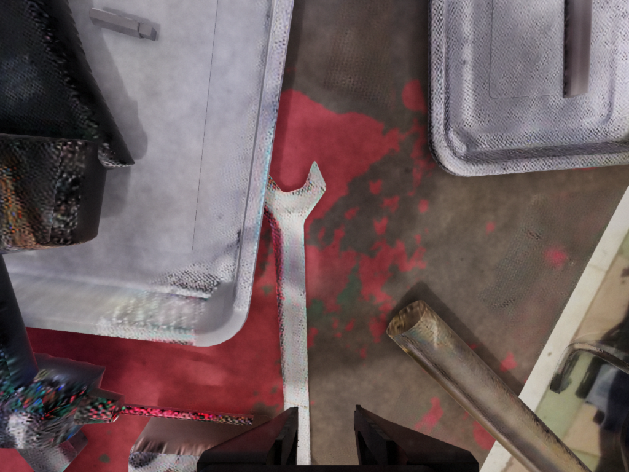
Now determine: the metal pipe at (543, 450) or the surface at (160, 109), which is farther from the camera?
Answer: Comparing the surface at (160, 109) and the metal pipe at (543, 450), the more distant object is the metal pipe at (543, 450).
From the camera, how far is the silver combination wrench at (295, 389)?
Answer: The camera sees the silver combination wrench at (295, 389) at a depth of 243 millimetres.
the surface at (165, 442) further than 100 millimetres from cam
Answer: Yes.
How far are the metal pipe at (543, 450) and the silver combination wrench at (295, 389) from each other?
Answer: The vector from the metal pipe at (543, 450) to the silver combination wrench at (295, 389) has a length of 226 millimetres.
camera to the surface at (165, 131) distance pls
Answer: From the viewpoint of this photo, the surface at (165, 131) is 209 millimetres away.
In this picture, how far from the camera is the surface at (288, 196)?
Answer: The scene depth at the surface at (288, 196) is 216 millimetres.
